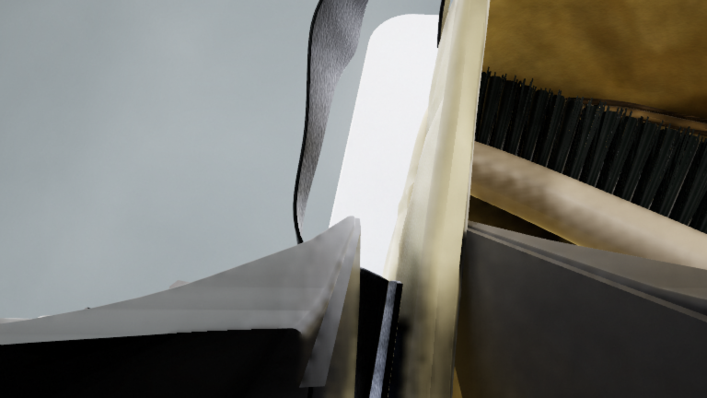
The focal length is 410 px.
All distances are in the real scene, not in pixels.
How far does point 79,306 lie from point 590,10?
1272 mm

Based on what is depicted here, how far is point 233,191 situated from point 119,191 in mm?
354

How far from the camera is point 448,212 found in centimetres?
6.7

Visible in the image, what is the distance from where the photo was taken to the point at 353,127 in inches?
13.28

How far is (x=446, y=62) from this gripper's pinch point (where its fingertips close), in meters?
0.046

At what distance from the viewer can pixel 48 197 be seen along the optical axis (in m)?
1.233

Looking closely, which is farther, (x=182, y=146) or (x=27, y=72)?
(x=27, y=72)

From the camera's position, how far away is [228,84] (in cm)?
132.5

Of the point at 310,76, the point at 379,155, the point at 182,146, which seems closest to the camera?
the point at 310,76

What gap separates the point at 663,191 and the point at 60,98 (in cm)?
169.7

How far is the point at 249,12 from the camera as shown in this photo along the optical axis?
1.448 m

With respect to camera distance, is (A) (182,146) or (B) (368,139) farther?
(A) (182,146)

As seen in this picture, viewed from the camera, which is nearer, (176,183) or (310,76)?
(310,76)

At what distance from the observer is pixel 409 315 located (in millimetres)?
82

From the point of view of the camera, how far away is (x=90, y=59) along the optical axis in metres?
1.453

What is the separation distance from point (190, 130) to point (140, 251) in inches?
15.38

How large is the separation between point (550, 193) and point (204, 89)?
133.6cm

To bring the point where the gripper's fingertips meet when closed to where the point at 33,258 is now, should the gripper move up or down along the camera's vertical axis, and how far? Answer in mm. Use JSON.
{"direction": "down", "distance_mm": 159}

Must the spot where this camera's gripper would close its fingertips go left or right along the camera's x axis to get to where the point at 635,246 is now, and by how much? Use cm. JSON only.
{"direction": "right", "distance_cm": 9.8}

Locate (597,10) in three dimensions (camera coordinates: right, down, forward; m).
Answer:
(0.107, -0.083, 0.180)

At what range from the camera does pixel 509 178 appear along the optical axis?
17.6cm

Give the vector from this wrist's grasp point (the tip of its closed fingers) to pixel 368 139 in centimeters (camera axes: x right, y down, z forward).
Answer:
(0.3, -5.5, 23.8)

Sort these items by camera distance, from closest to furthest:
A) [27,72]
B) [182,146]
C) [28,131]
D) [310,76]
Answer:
[310,76]
[182,146]
[28,131]
[27,72]

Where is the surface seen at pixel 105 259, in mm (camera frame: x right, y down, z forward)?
(-679, 165, 1126)

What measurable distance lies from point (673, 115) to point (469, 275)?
22.3 cm

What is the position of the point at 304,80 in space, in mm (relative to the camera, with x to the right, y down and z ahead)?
(-155, -372, 1292)

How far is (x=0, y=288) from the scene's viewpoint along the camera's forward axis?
1.129m
